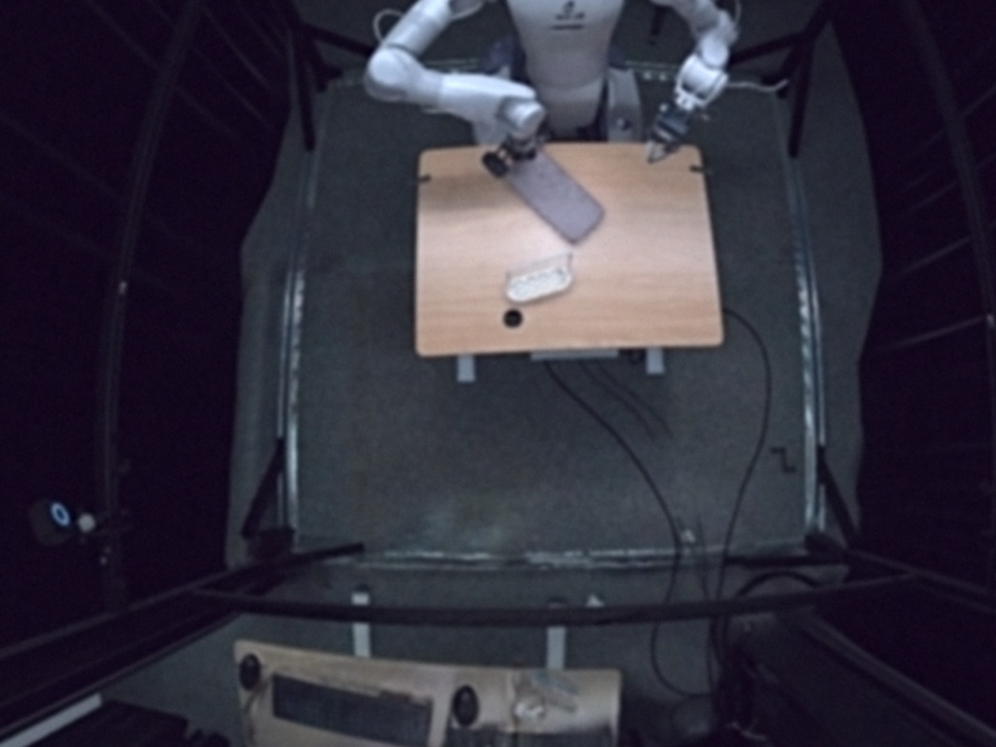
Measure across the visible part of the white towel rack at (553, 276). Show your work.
True size ≈ 16.0 cm
Edges: (506, 288), (569, 270)
Size in the image = sqrt((569 - 506)^2 + (288 - 270)^2) = 66 px
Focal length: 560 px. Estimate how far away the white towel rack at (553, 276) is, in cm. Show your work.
Depth = focal length * true size / size in the image = 560 * 16.0 / 66 = 135.8 cm
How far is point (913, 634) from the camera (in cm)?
141.4
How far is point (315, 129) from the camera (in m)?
2.021
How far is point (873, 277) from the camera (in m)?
2.081
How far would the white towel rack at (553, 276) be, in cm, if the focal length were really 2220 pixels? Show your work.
Depth = focal length * true size / size in the image = 2220 * 16.0 / 66 = 538.2 cm
